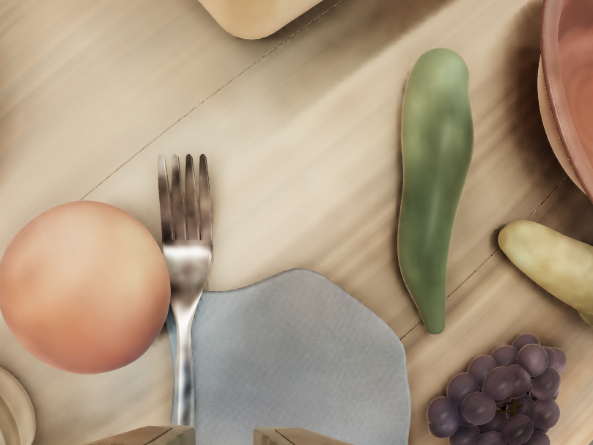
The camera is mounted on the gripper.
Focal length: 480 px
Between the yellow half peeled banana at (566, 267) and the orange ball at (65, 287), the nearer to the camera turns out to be the orange ball.
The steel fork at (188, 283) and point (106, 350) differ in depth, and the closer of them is point (106, 350).
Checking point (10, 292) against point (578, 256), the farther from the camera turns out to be point (578, 256).
